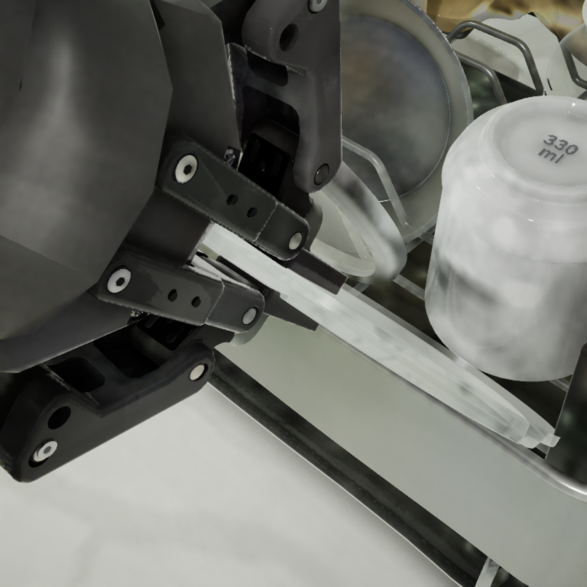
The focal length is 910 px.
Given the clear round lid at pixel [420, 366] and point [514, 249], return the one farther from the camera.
Ranking the clear round lid at pixel [420, 366] and point [514, 249] by depth, the farther comes out as point [514, 249].
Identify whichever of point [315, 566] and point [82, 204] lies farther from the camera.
Comparing point [82, 204] and point [315, 566], the more distant object is point [315, 566].
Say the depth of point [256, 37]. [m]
The distance from the camera to point [256, 37] is 0.184 m.
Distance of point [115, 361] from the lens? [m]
The z-distance from the camera to point [115, 361] is 0.230 m.
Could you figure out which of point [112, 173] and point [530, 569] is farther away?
Seen from the camera, of point [112, 173] and point [530, 569] the further one is point [530, 569].
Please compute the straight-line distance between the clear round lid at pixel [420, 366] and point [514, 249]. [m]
Measured in 3D, the distance from the clear round lid at pixel [420, 366] to point [514, 249] is 0.097 m.
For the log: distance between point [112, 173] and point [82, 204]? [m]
The segment joining point [112, 173] and point [82, 204] has a length of 0.007 m.
